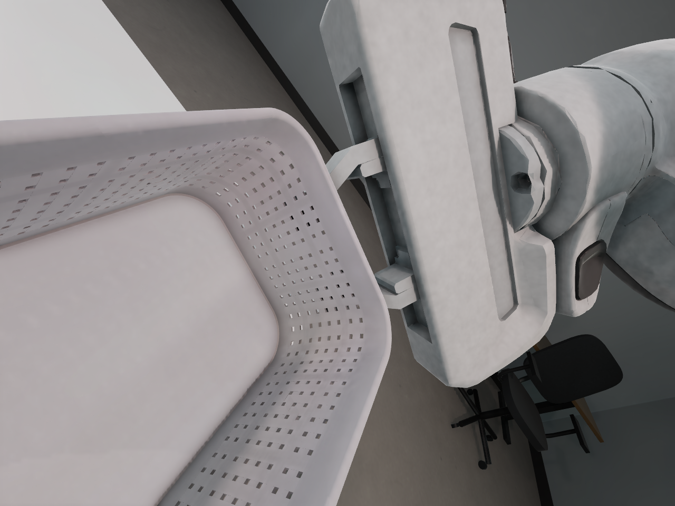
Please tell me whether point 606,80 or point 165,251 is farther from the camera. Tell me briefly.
Point 606,80, I'd say.
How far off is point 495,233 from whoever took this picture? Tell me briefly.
Depth: 15.2 cm.
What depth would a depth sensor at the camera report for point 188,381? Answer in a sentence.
I'd say 10.3 cm.
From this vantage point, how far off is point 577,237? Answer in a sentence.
I'd say 14.4 cm.
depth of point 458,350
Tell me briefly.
15.2 cm, roughly.
